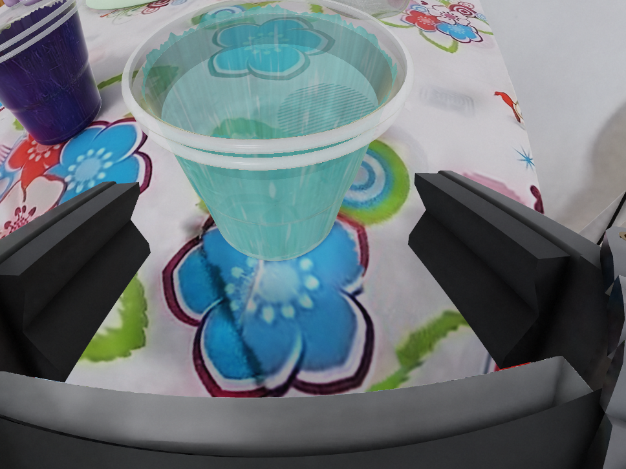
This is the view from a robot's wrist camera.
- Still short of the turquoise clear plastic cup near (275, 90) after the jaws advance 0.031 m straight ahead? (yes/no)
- Yes
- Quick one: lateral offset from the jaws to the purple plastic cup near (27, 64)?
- Left: 0.121 m
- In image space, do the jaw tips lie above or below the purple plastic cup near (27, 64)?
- Below
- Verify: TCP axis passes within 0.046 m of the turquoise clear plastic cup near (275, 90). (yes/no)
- Yes
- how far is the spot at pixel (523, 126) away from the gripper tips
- 0.183 m
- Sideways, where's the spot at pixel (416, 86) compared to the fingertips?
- Right: 0.088 m
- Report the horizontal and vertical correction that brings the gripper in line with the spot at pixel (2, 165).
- Left: 0.178 m / up: 0.005 m
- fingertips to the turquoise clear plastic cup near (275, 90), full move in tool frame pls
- Left: 0.001 m / up: 0.033 m / forward: 0.041 m
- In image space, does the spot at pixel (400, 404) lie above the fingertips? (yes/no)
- No
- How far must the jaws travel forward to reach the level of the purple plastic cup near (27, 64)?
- 0.045 m
